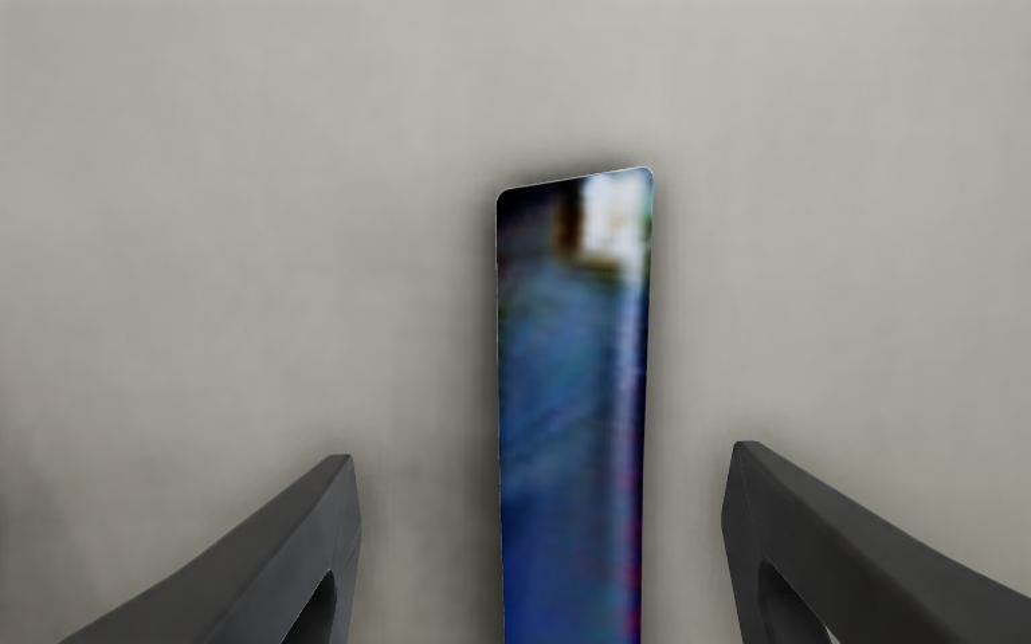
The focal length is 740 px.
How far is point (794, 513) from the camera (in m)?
0.074
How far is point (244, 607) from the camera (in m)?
0.061
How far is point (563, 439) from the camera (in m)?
0.100
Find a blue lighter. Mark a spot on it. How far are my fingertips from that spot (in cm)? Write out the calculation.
Where the fingertips would meet: pixel (539, 487), depth ≈ 9.8 cm
Blue lighter: pixel (565, 513), depth ≈ 10.0 cm
Ahead = object depth - fingertip depth = 10.0 - 9.8 = 0.2 cm
Right of the fingertips ≈ 0.4 cm
Down from the fingertips ≈ 0.4 cm
Straight-line distance = √(ahead² + right² + down²) = √(0.2² + 0.4² + 0.4²) = 0.6 cm
